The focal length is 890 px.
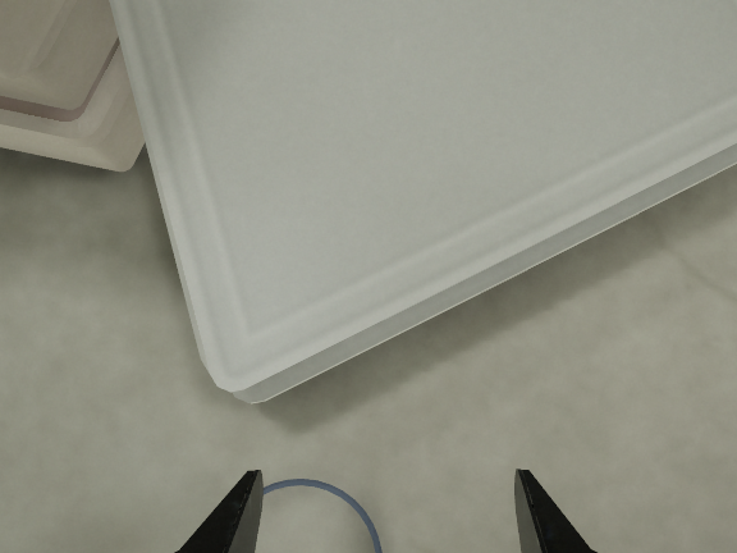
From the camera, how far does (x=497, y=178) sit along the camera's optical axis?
0.221 m

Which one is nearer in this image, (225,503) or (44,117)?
(225,503)

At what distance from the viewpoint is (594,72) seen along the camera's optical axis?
22.6cm

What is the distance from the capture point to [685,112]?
224 millimetres

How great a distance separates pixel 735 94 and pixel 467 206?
0.250 ft

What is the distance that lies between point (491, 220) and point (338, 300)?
0.141 feet

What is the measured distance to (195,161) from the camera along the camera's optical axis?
22.2cm

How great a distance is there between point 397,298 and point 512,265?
49mm

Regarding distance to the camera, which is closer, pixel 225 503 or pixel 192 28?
pixel 225 503

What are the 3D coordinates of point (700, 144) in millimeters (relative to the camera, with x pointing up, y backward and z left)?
(34, -222, -85)

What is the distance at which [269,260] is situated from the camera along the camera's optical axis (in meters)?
0.217

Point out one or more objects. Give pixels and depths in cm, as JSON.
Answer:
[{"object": "blue-grey bangle", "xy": [353, 504], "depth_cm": 26.5}]

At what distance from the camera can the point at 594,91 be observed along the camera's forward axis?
225mm

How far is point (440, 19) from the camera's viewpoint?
229 millimetres

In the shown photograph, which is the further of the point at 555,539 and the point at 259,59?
the point at 259,59

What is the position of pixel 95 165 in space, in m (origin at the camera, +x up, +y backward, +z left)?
(0.035, -0.285, 0.087)

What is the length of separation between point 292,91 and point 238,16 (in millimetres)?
25

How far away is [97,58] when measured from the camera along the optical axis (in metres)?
0.245
